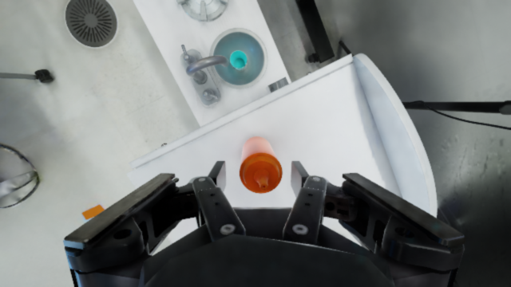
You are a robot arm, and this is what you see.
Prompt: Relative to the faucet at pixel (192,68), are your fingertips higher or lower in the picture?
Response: Lower

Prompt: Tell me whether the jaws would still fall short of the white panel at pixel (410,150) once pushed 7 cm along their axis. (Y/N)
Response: N

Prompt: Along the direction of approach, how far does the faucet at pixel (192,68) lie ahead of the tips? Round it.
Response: Roughly 0.30 m

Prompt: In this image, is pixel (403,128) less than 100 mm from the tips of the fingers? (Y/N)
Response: N

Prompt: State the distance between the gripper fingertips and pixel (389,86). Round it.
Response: Roughly 0.16 m

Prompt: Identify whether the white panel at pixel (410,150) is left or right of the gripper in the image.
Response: Right

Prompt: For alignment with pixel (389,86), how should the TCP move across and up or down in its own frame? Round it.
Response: Right: 0.13 m / up: 0.07 m

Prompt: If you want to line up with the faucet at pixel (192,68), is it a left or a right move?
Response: Left

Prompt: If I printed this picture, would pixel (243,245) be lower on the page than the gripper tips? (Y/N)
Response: Y

